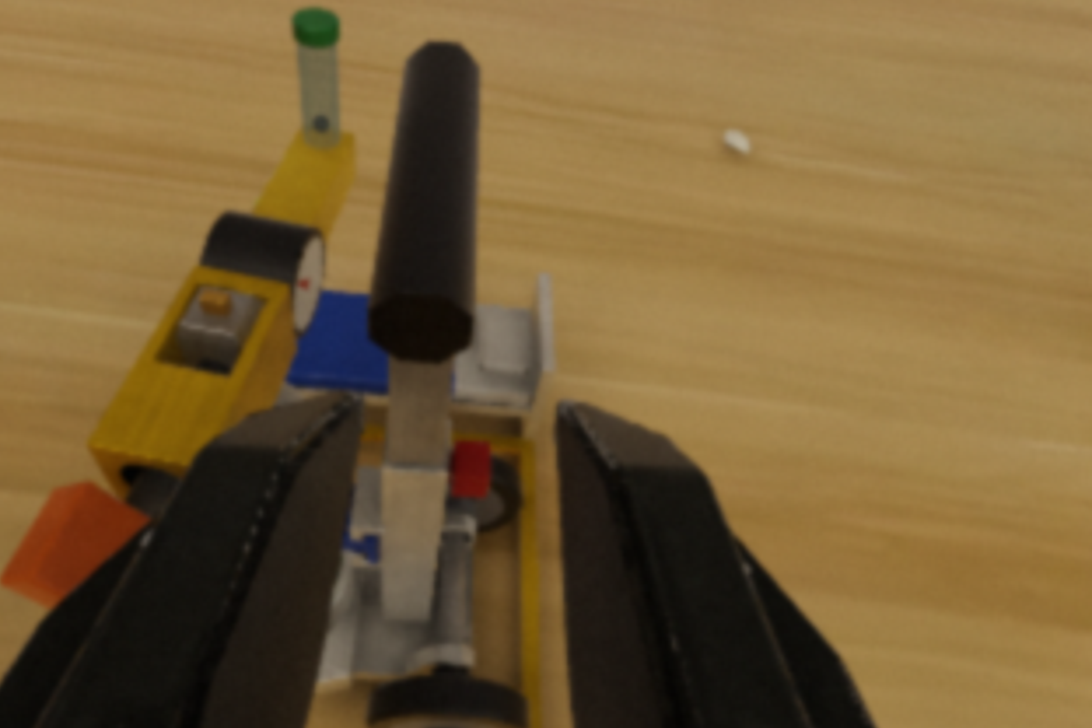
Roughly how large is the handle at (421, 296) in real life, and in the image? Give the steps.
True size ≈ 8.3 cm
Endpoints: (417, 461), (429, 42)
Size in pixels = sqrt((429 - 417)^2 + (461 - 42)^2) = 419 px
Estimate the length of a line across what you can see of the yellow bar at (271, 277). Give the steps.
True size ≈ 2.7 cm
Endpoints: (204, 245), (317, 300)
Size in pixels = sqrt((317 - 204)^2 + (300 - 245)^2) = 126 px
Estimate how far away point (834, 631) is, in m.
0.258
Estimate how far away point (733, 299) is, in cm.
36.5
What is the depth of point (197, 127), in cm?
41.9
